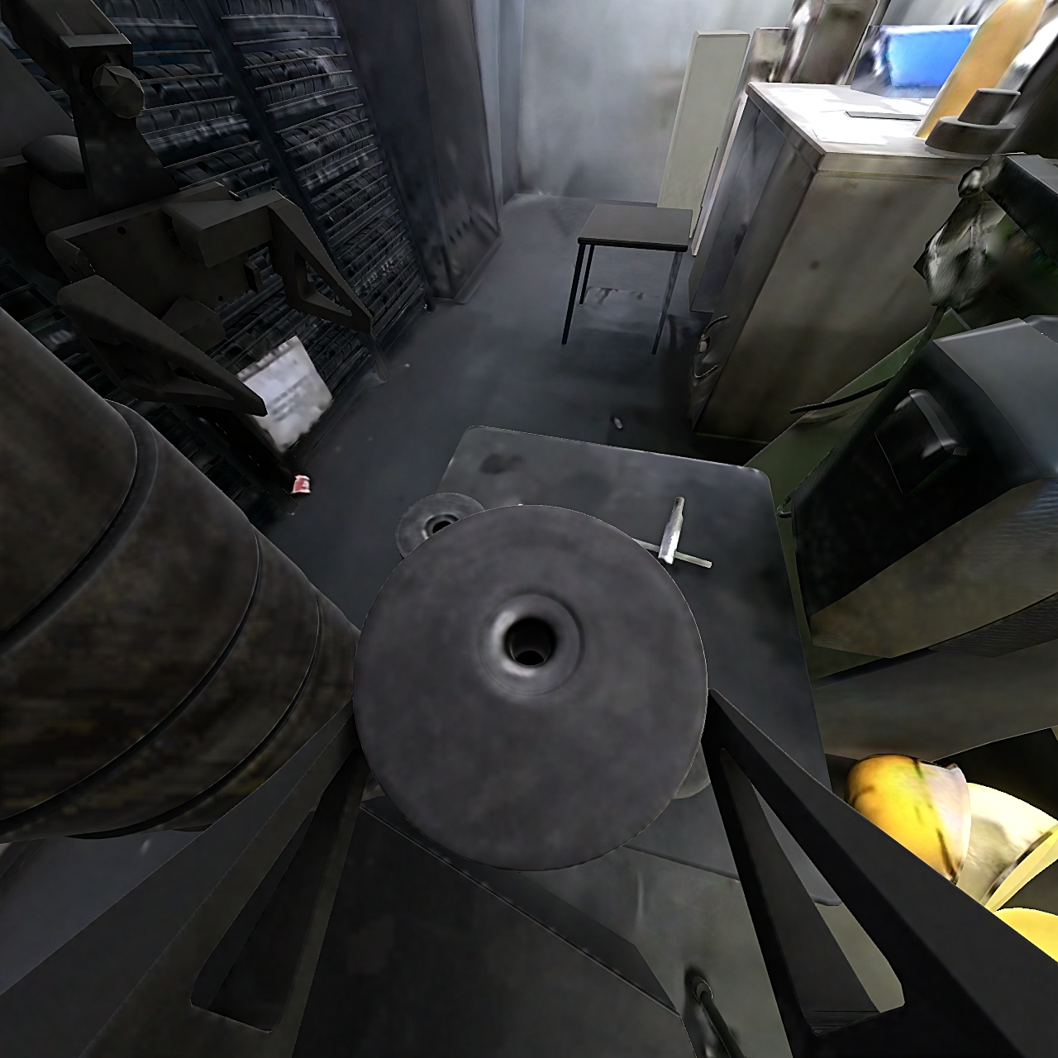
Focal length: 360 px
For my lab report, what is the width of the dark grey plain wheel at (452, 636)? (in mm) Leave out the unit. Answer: 94
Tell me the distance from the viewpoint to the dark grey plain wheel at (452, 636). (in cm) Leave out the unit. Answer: 10.3
